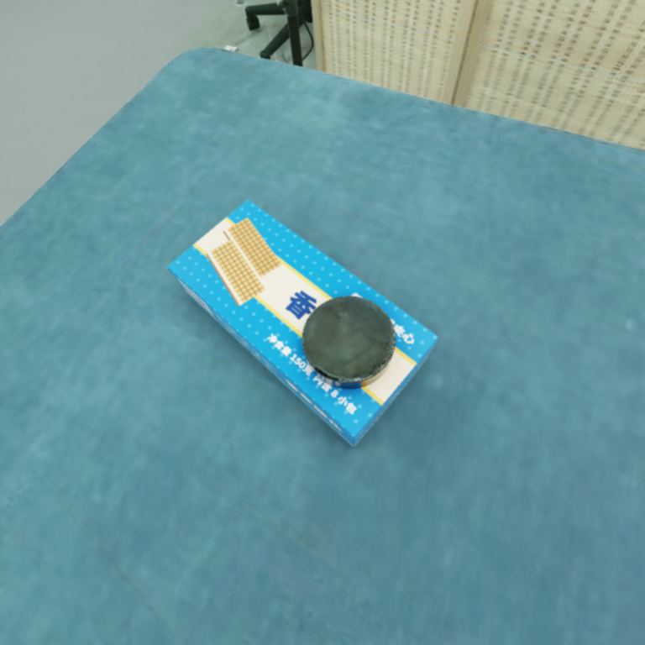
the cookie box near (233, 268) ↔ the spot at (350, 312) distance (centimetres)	10.9
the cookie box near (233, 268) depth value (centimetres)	31.1
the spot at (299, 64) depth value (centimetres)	92.0
